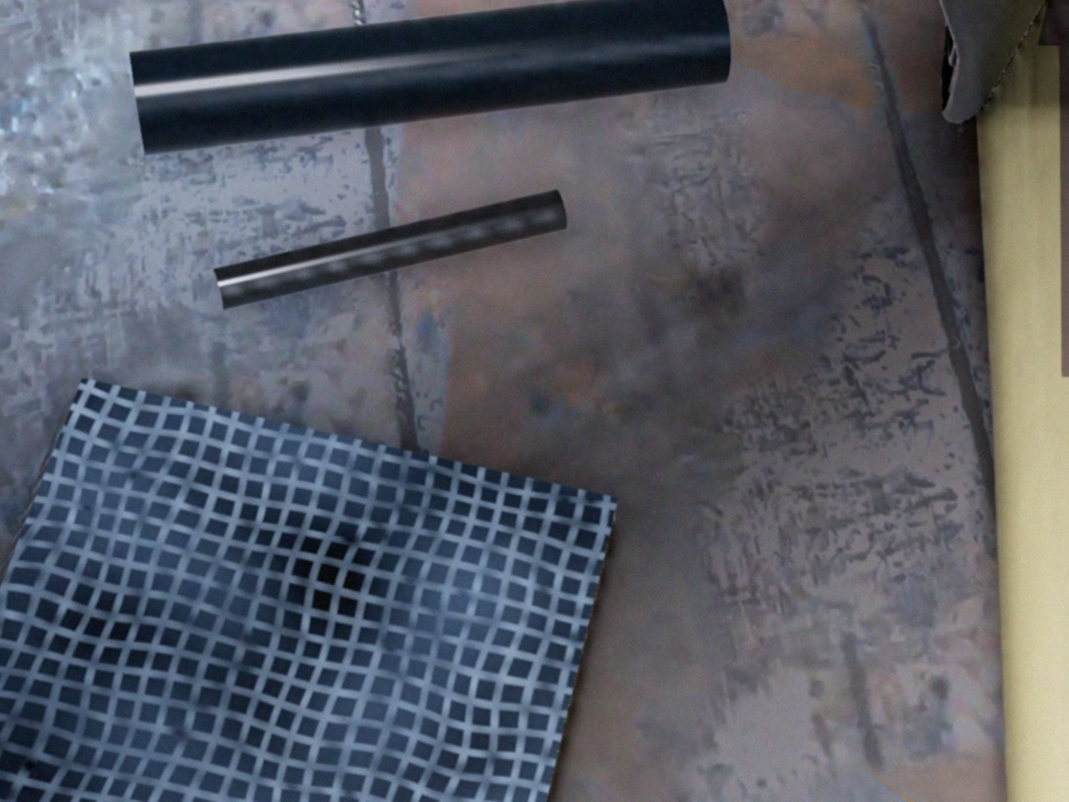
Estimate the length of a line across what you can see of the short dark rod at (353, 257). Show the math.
Real span: about 7.0 cm
Edges: (216, 290), (564, 207)
Span in pixels = sqrt((564 - 216)^2 + (290 - 207)^2) = 358 px
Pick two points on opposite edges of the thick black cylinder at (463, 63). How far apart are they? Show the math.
Real span: about 12.0 cm
Edges: (136, 104), (729, 30)
Span in pixels = sqrt((729 - 136)^2 + (104 - 30)^2) = 598 px
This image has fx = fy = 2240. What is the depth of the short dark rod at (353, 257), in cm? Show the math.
Depth = focal length * real span / span in pixels = 2240 * 7.0 / 358 = 43.8 cm
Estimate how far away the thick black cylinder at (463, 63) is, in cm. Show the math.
Depth = focal length * real span / span in pixels = 2240 * 12.0 / 598 = 44.9 cm
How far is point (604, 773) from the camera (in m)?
0.40
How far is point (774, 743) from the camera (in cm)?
40.1
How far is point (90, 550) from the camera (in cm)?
39.3
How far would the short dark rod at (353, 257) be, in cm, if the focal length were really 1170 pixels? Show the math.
Depth = focal length * real span / span in pixels = 1170 * 7.0 / 358 = 22.9 cm
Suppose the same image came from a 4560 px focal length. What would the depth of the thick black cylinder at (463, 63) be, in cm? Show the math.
Depth = focal length * real span / span in pixels = 4560 * 12.0 / 598 = 91.5 cm
